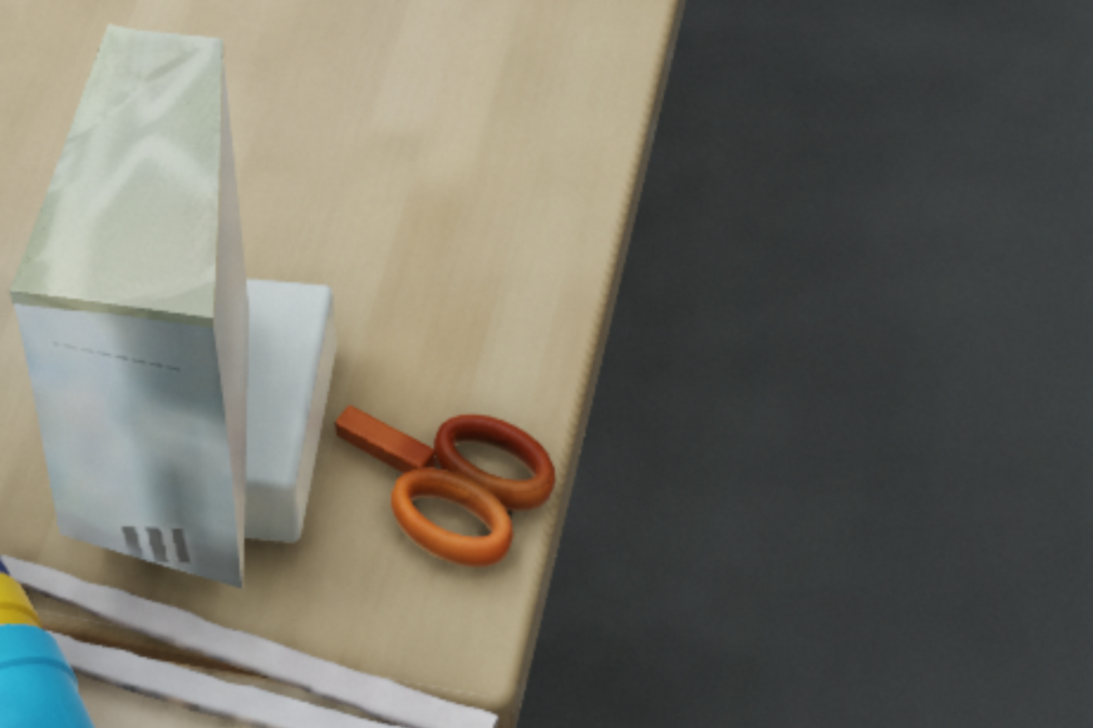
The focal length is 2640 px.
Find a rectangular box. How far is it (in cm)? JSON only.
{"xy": [100, 326], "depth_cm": 92.9}
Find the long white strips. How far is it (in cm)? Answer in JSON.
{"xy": [55, 586], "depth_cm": 108.5}
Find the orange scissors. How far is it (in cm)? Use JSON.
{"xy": [406, 454], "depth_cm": 111.2}
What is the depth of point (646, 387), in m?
2.325
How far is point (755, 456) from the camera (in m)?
2.275
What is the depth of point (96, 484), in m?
1.014
